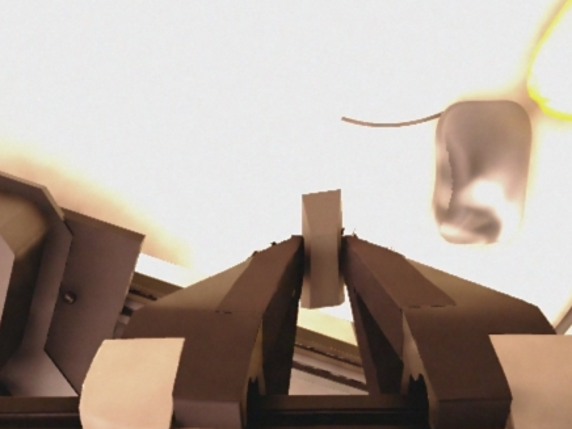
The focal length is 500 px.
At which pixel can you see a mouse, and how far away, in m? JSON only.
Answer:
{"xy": [470, 210], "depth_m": 0.317}

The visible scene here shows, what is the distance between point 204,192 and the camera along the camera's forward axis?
343 millimetres

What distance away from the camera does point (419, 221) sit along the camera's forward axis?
0.356 m

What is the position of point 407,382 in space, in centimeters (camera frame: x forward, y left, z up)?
(9.0, -2.2, -3.0)

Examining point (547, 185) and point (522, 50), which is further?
point (547, 185)

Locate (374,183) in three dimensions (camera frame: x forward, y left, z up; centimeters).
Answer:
(34.5, -6.1, 2.2)

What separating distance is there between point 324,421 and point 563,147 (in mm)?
323

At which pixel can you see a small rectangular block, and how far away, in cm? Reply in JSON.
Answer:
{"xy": [326, 248], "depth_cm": 15.1}

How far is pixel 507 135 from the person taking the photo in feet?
1.020

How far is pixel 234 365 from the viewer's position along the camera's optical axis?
0.080 metres

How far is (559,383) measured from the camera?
0.246ft

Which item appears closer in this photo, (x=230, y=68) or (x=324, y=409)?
(x=324, y=409)

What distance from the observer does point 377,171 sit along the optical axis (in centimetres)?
34.2

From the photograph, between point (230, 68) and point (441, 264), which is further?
point (441, 264)

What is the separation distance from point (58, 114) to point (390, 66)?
21.3cm

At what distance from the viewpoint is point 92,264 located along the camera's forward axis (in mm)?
308

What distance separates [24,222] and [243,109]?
0.145 m

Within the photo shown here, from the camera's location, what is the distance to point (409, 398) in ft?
0.280

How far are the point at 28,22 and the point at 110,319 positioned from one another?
0.188 meters
